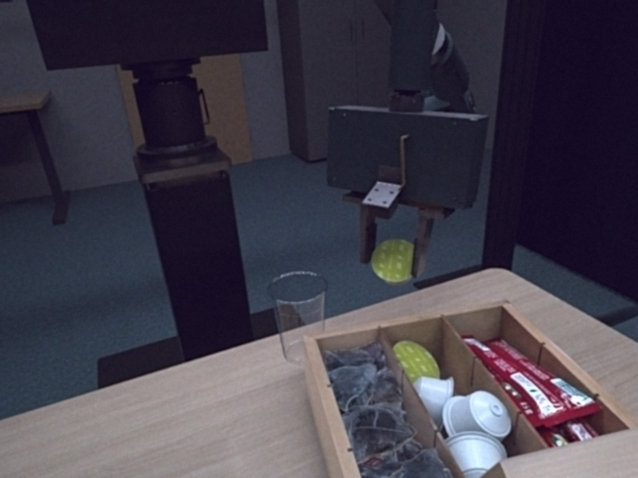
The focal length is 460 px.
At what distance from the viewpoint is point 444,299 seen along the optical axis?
652mm

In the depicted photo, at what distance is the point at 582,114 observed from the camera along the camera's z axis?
1.772 m

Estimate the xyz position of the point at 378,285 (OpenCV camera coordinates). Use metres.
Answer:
(0.254, 0.198, 1.984)

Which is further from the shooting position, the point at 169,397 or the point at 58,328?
the point at 58,328

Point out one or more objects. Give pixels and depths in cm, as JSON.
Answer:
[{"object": "pyramid tea bag", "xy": [368, 426], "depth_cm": 37.1}, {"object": "white coffee capsule", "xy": [457, 419], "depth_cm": 37.6}, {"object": "stick sachet", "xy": [530, 388], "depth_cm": 39.8}, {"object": "clear plastic cup", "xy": [304, 317], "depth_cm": 50.8}]

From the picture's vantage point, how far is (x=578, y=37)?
5.649 feet

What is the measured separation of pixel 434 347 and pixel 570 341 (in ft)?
0.598

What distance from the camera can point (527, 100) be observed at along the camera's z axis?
1485 mm

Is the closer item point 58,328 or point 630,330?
point 630,330

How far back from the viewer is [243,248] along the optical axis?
7.863ft

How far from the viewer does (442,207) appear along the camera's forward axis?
0.444 m

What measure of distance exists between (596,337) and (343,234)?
6.360ft

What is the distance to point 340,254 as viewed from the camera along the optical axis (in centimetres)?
226.9

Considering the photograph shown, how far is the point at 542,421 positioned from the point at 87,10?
0.701m

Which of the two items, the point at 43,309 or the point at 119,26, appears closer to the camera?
the point at 119,26

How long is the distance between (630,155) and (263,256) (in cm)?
157.2

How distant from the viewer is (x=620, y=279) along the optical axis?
1.768m

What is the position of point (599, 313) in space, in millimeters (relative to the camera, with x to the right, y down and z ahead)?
(1033, 274, 1705)
